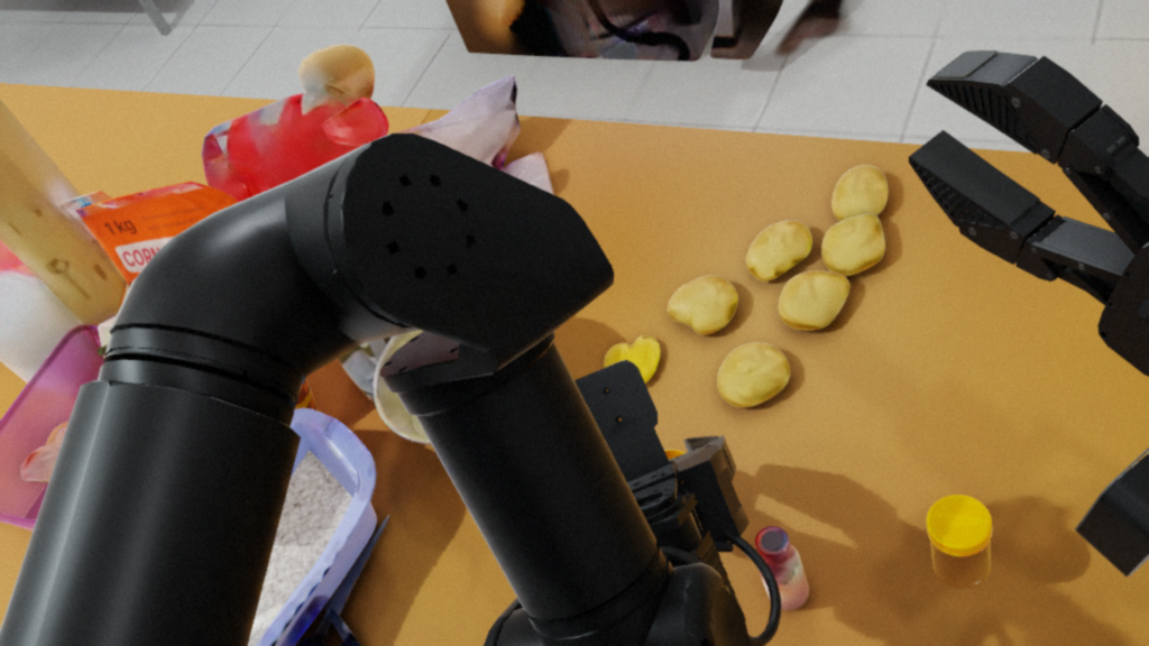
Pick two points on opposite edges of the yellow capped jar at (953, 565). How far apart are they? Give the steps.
Real span ≈ 4.0 cm
Edge pixels: (932, 565), (990, 565)
Span in the image = 990 − 932 = 58 px
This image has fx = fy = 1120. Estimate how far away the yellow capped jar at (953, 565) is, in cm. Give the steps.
Distance = focal length × real span ÷ span in the image = 1120 × 4.0 ÷ 58 = 77.2 cm
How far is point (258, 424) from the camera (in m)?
0.410
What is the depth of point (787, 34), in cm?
245.7
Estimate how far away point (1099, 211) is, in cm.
50.8
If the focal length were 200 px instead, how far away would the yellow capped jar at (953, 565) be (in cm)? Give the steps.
Distance = focal length × real span ÷ span in the image = 200 × 4.0 ÷ 58 = 13.8 cm
